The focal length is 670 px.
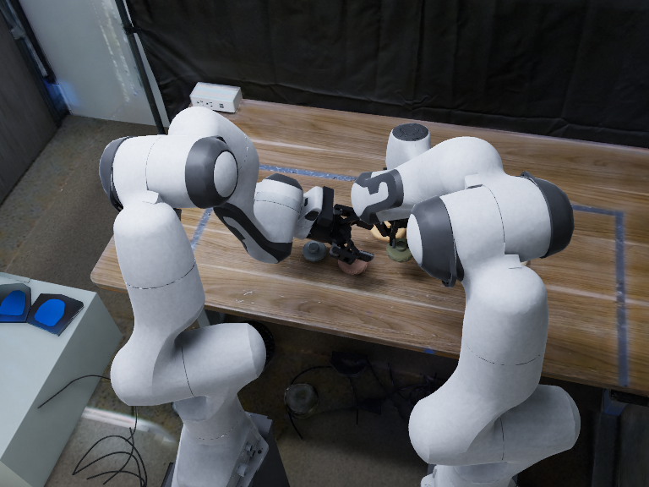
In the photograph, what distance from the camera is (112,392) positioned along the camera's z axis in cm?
242.7

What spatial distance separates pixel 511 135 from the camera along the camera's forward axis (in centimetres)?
187.8

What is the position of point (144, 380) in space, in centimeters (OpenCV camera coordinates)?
(-28.4, 21.6, 105.4)

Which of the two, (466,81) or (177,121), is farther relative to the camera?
(466,81)

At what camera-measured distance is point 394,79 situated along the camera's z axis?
6.054ft

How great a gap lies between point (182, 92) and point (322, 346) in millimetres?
1044

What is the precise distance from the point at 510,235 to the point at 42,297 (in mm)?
1917

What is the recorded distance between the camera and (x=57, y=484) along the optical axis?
2.231 m

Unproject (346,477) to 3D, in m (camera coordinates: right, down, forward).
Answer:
(0.071, 0.765, 2.184)

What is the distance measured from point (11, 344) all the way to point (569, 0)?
1960 millimetres

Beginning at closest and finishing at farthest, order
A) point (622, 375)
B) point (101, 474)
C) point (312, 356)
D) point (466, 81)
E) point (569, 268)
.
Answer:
point (622, 375) → point (569, 268) → point (466, 81) → point (101, 474) → point (312, 356)

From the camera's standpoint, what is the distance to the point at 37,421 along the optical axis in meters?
2.127

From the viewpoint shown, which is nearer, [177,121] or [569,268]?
[177,121]

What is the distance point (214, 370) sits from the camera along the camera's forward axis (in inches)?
42.05

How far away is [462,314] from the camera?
1.531 meters

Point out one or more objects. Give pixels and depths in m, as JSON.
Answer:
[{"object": "blue grey ring", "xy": [314, 252], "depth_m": 1.644}, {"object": "green ring", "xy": [400, 255], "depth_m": 1.524}, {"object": "white power outlet box", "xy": [227, 96], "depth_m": 1.990}]

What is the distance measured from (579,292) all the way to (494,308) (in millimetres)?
819

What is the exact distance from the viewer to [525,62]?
5.554 ft
